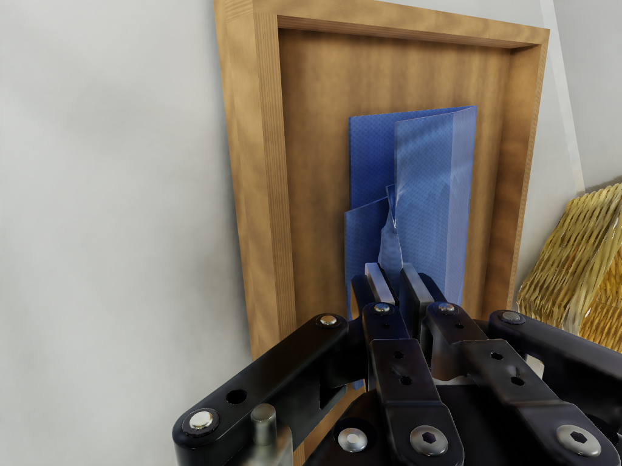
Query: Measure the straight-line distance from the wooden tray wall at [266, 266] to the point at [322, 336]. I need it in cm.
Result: 3.9 cm.
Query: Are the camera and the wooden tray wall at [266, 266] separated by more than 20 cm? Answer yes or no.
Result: No.
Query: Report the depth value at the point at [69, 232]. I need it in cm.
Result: 12.0 cm.
